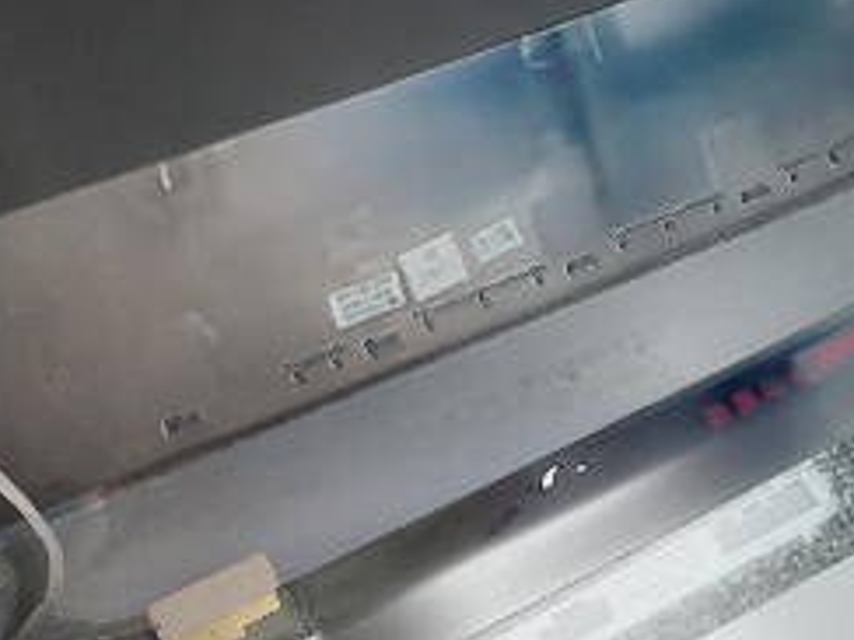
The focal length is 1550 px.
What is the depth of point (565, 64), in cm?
32.0
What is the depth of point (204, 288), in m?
0.295
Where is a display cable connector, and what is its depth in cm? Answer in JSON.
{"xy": [229, 589], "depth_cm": 26.5}
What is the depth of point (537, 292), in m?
0.318
